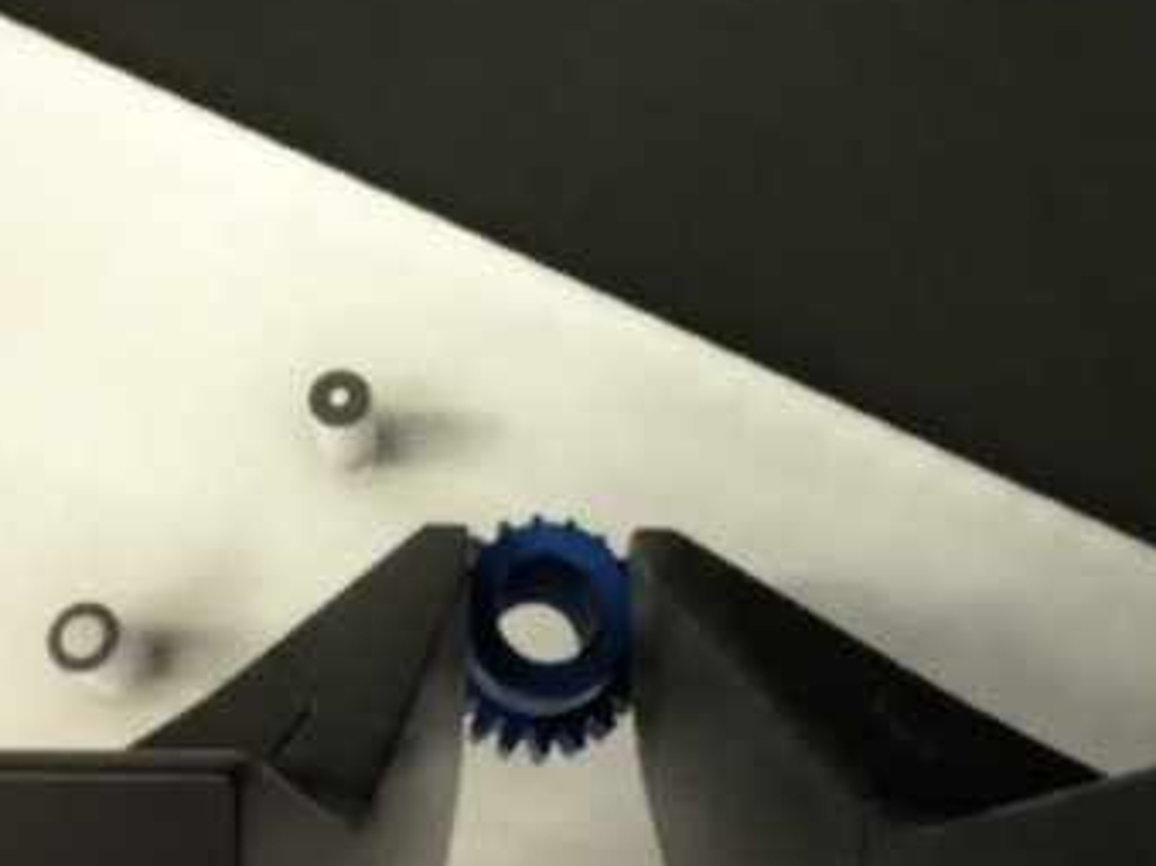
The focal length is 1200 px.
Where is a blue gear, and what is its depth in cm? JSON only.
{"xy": [543, 697], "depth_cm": 10.3}
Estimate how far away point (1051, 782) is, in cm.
6.1
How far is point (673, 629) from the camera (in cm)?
9.0
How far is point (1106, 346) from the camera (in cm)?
18.9
